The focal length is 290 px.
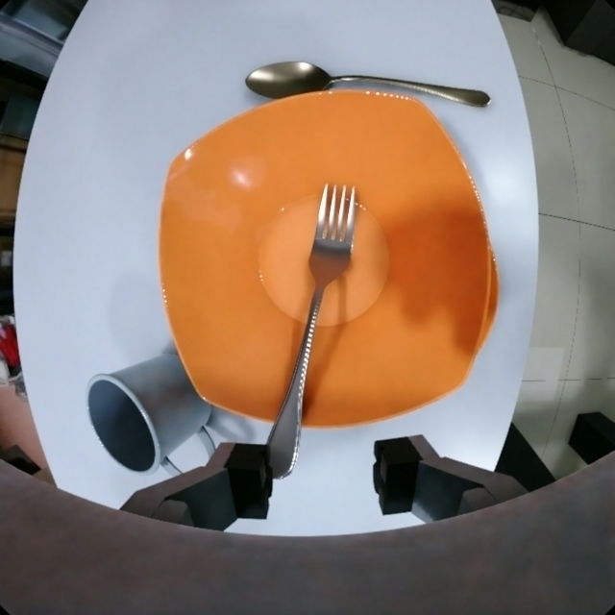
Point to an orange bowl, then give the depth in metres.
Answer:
(407,344), 0.167 metres

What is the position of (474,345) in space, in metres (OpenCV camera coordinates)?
(0.085, 0.019, 0.133)

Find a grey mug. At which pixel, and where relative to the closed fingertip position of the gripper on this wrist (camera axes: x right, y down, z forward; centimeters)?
[117, 404], offset (-18.1, 4.2, 14.2)

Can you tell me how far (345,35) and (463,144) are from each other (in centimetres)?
14.9

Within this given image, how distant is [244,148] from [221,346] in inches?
5.17

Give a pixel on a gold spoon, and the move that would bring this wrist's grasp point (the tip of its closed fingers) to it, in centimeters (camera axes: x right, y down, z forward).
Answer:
(291, 79), offset (-1.8, -24.3, 11.7)

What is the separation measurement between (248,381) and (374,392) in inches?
3.11

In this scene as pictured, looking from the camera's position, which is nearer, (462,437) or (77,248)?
(462,437)

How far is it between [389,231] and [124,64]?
1.345ft

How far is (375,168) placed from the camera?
16.6cm

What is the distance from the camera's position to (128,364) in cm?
27.6

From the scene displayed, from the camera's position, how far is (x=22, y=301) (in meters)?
0.34

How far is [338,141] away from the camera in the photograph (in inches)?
6.41

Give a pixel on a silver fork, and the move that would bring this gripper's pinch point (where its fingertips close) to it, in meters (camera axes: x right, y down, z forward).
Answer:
[288,426], offset (-0.016, 0.023, 0.081)

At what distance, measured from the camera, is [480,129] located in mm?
172

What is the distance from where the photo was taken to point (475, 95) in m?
0.17

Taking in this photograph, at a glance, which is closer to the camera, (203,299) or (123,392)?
(203,299)

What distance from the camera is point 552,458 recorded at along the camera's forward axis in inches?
32.35

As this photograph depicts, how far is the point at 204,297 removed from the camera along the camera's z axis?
19.2cm

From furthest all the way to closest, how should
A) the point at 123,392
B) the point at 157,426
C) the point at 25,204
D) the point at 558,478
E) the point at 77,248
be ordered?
the point at 558,478, the point at 25,204, the point at 77,248, the point at 123,392, the point at 157,426

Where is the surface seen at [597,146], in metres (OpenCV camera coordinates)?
(1.169, -0.650, 0.641)
